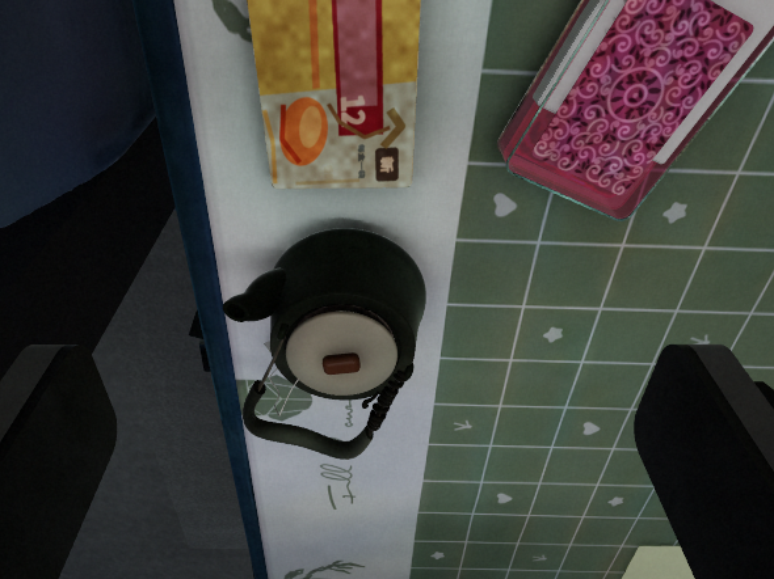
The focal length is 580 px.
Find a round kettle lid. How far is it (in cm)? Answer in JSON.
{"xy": [319, 350], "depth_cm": 30.8}
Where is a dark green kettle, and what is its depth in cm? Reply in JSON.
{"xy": [387, 283], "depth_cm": 30.9}
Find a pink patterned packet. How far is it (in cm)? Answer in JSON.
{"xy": [652, 51], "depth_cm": 25.6}
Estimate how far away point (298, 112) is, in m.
0.282
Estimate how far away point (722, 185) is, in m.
0.327
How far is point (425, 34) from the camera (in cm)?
27.9
